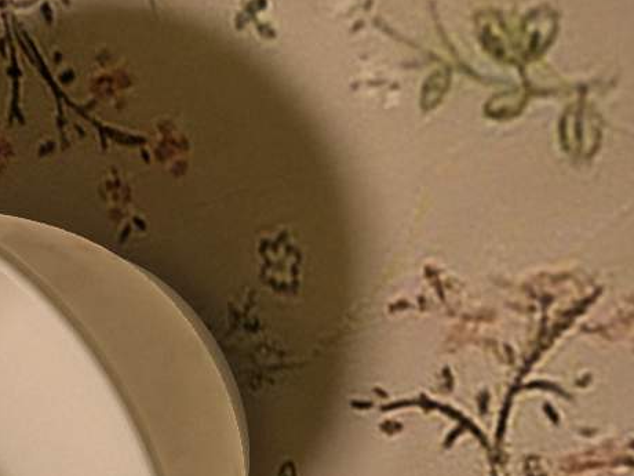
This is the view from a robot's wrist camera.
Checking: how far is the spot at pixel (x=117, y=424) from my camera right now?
0.214 meters
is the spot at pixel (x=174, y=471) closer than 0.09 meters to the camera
nope
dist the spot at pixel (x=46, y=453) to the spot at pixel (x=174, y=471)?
0.076 meters
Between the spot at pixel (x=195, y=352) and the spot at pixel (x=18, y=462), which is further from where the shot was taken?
the spot at pixel (x=18, y=462)
